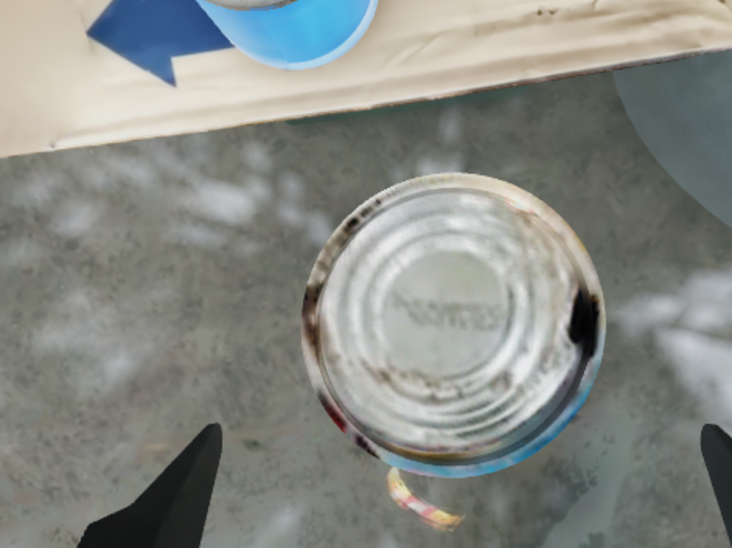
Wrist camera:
With a tolerance of 4 centimeters, is the gripper pointed at pixel 417,367?
=> Yes
Check whether pixel 238,47 lies right of the TCP.
=> No
Figure out whether pixel 333,16 lies left or right of the hand.
=> Left
What's the forward offset of pixel 417,367 from the fingertips along the tool axis?
=> 2.3 centimeters
